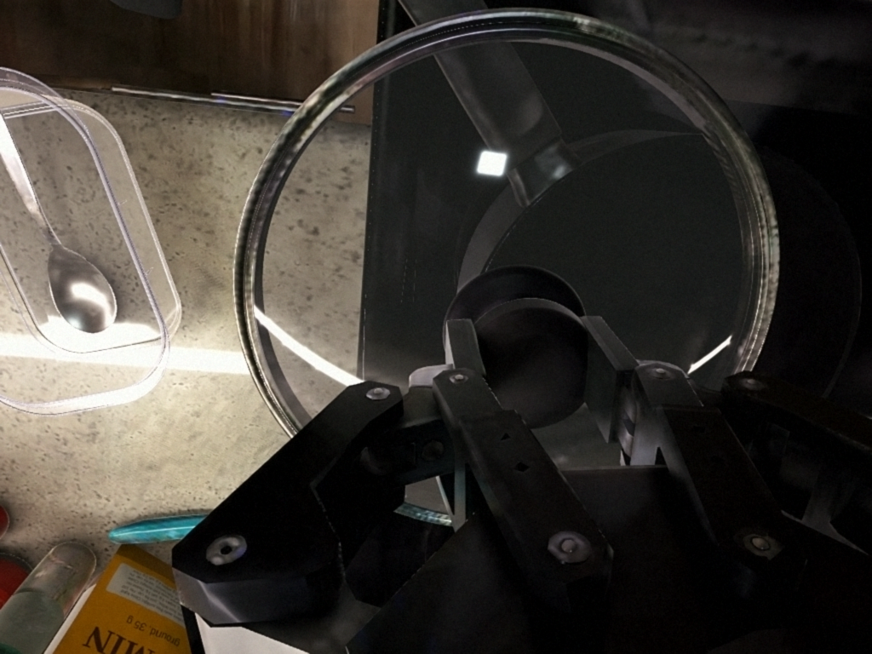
Please tell me the depth of the spice jar at 33,615 as seen from the camera. No need to be exact. Approximately 0.40 meters
From the fingertips, how would one move along the gripper's axes to arrive at the teal rod? No need to be exact. Left: 0.24 meters / down: 0.25 meters / forward: 0.21 meters
What distance lies between the metal spoon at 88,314 and the tips of the gripper? No need to be exact. Approximately 0.35 meters
is the spice jar at 33,615 left of the jaws
Answer yes or no. Yes
